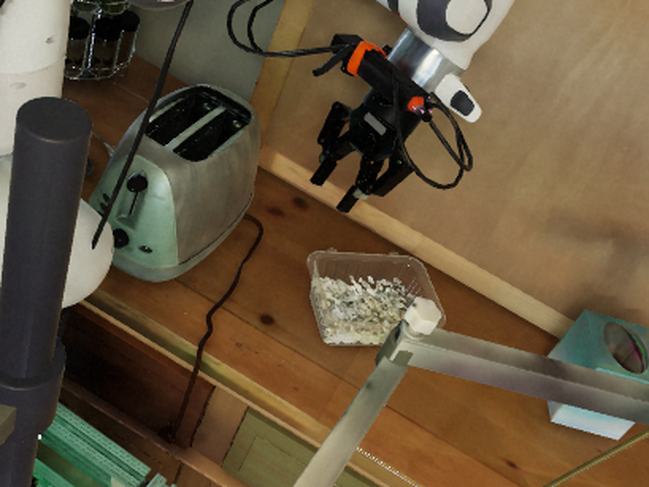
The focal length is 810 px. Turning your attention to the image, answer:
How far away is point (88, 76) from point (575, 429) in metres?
0.956

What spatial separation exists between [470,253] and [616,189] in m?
0.247

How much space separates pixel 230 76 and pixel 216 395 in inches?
22.26

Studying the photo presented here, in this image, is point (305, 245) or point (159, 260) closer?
point (159, 260)

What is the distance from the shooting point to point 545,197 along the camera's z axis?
117.4cm

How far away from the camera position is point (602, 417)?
1.142m

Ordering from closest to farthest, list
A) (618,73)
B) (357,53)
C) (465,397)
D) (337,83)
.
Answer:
(357,53) → (618,73) → (465,397) → (337,83)

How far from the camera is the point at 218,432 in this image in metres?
1.187

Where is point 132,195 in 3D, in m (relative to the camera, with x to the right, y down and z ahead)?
(-0.242, -0.060, 1.019)

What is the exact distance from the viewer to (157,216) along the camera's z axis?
3.331 ft

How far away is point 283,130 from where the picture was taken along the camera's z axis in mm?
1292

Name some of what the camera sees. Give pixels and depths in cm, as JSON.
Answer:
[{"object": "spice rack", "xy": [89, 76], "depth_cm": 135.8}, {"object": "power cord", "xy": [165, 432], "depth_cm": 120.6}]

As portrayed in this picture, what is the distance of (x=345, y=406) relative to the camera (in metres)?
1.054

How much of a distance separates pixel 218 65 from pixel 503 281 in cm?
60.9

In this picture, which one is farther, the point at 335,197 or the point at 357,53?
the point at 335,197

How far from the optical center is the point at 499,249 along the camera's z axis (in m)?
1.247

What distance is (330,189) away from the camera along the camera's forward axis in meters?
1.316

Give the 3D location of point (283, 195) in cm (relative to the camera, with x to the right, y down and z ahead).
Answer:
(-6.7, -7.8, 131.5)
